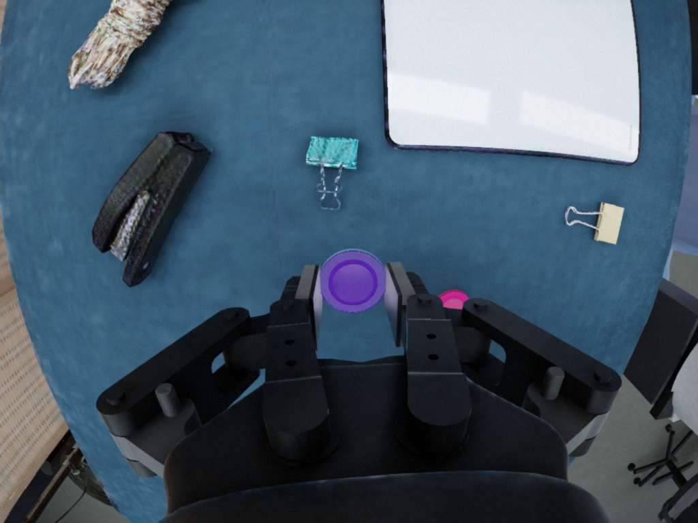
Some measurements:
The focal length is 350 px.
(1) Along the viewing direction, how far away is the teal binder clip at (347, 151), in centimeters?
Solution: 21.8 cm.
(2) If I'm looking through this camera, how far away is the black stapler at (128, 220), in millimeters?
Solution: 225 mm.
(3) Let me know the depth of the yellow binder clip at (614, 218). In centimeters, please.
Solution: 23.2 cm.
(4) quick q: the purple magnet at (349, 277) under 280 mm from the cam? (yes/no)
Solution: Yes.
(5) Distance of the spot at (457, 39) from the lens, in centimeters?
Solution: 19.9 cm.
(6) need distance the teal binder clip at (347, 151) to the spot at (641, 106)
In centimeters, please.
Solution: 25.9 cm.
